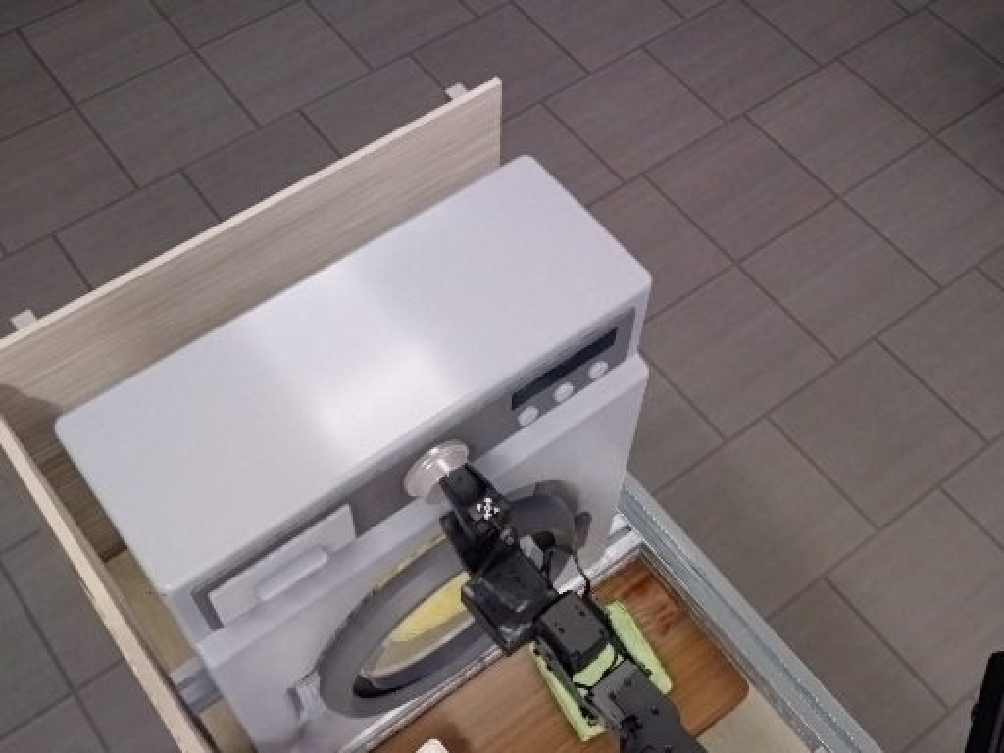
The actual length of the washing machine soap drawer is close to 0.10m.
